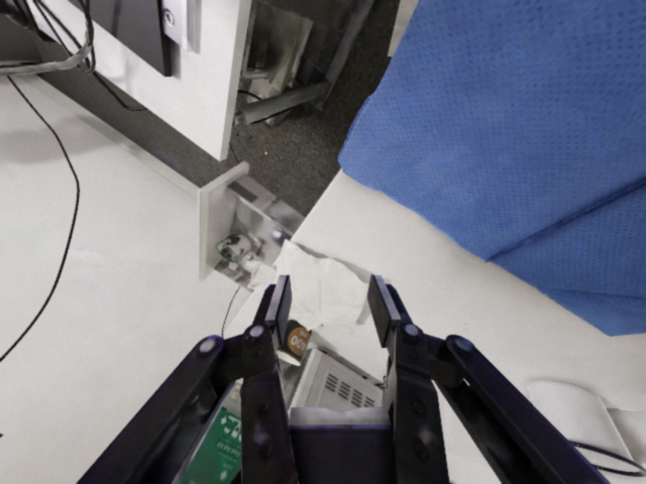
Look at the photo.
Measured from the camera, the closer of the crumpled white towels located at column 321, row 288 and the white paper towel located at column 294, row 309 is the crumpled white towels.
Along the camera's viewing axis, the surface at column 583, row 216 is 152 mm out.
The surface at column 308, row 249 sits 315 mm from the camera.
